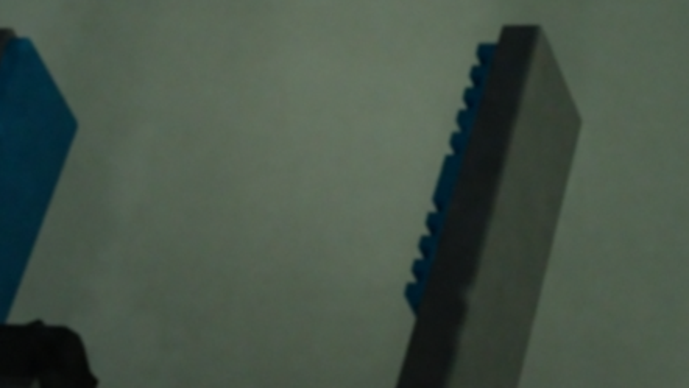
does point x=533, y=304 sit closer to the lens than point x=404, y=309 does Yes.
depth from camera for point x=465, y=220 The depth of point x=465, y=220 is 21.1 inches.
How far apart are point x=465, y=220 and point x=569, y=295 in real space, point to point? A straight line from point x=465, y=220 to point x=569, y=295 would be 8.8 inches long.
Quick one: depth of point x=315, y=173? Point x=315, y=173 lies at roughly 30.6 inches from the camera.
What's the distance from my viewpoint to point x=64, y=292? Point x=64, y=292 appears at a camera distance of 31.6 inches.
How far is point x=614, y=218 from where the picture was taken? Point x=614, y=218 is at a depth of 29.6 inches.
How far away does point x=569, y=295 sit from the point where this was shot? The camera sees point x=569, y=295 at a depth of 29.9 inches.
